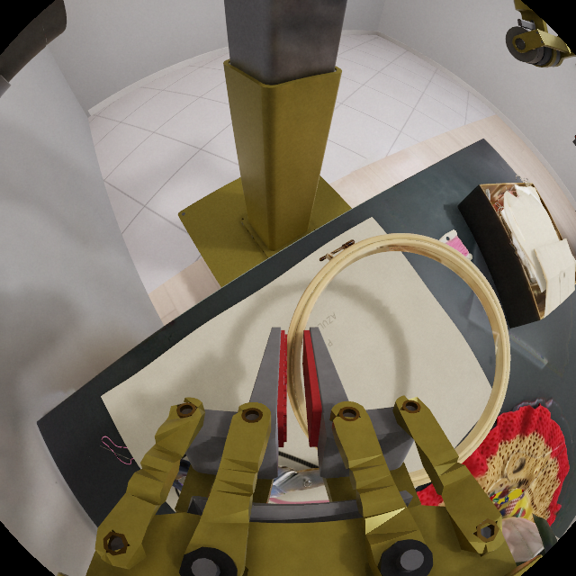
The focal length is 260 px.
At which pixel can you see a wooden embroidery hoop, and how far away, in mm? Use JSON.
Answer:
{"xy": [352, 253], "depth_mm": 144}

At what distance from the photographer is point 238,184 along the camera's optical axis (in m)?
0.830

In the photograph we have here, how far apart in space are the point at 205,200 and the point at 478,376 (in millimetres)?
865

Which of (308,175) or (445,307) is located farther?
(308,175)

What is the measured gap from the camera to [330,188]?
0.839 m

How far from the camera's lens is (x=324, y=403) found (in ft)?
0.247

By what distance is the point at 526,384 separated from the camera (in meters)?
0.196

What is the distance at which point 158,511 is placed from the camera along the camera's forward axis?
0.151m

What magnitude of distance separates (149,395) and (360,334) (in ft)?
0.622

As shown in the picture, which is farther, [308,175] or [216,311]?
[308,175]

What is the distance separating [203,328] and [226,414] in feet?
0.470

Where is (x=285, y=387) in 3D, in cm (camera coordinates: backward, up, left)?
(-8.7, -3.6, 0.1)

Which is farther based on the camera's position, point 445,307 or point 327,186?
point 327,186

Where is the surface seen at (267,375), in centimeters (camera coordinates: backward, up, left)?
(-9.0, -3.2, 0.7)

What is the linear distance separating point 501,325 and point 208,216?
2.676ft

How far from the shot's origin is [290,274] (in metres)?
0.221

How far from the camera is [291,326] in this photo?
131mm

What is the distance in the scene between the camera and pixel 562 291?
6.87 inches
